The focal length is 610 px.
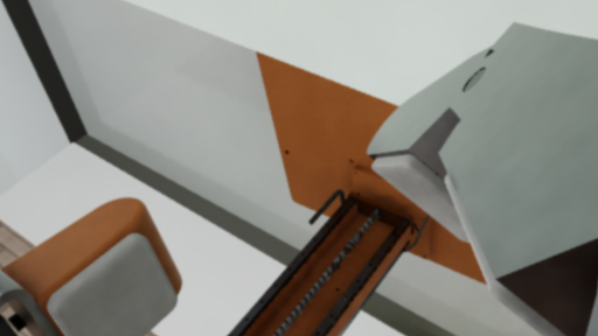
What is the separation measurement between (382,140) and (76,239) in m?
0.069

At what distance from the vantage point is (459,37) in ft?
1.077

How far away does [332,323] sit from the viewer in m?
0.998

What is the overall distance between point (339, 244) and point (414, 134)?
1065 millimetres

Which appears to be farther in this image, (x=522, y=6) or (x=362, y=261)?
(x=362, y=261)

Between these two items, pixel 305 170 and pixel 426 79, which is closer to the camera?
pixel 426 79

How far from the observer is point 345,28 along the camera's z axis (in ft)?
1.233

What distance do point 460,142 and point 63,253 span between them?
0.089m

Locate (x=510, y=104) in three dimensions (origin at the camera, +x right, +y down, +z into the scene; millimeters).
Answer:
(26, -8, 75)

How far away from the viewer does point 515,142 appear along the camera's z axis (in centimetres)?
6.6

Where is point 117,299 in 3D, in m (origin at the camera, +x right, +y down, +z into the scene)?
(-0.038, 0.028, 0.128)

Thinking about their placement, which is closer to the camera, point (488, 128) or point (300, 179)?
point (488, 128)

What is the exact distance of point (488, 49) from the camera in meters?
0.104

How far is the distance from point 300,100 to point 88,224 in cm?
106.8

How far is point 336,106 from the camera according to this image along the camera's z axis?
44.73 inches

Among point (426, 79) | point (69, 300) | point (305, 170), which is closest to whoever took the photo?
point (69, 300)

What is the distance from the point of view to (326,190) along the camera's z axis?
1.339m

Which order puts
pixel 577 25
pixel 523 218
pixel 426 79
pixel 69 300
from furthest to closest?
1. pixel 426 79
2. pixel 577 25
3. pixel 69 300
4. pixel 523 218

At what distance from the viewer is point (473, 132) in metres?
0.080

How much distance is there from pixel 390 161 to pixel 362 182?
3.616ft

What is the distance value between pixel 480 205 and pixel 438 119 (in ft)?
0.135

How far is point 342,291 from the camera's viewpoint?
3.544 ft

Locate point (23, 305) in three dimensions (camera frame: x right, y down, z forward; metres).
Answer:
(-0.053, 0.026, 0.116)
